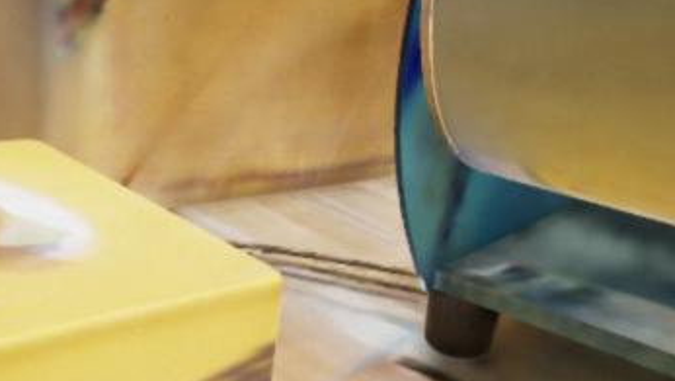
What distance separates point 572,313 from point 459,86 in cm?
12.6

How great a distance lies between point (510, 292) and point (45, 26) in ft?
0.819

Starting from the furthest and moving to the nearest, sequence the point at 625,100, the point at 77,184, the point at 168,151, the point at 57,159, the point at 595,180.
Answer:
the point at 168,151, the point at 57,159, the point at 77,184, the point at 595,180, the point at 625,100

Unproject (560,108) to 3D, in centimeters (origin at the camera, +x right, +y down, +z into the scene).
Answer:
(5.7, -2.1, 24.3)

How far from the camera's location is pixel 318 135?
555 mm

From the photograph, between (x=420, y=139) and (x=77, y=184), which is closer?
(x=77, y=184)

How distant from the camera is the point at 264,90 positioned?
516 mm

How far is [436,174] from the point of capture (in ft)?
1.145

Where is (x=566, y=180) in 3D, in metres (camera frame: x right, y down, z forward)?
(0.064, -0.003, 0.267)

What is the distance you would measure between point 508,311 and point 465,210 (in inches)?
1.81

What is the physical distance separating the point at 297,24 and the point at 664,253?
22.5cm

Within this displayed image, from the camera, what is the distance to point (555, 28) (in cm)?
23.3

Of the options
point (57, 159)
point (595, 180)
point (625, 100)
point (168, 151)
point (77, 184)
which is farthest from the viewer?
point (168, 151)

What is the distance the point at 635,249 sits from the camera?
1.405 feet

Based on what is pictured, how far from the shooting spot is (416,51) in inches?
12.32

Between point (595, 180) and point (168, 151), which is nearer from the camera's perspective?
point (595, 180)

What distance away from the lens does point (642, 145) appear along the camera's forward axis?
0.772 feet

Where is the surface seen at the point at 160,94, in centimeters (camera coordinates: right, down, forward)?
(-9.0, -4.9, 47.0)

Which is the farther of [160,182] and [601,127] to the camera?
[160,182]

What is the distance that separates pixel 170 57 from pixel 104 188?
0.188 meters

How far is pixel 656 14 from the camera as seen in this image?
218 mm

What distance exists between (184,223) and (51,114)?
20.8 centimetres

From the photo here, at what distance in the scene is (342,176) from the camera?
1.896 ft
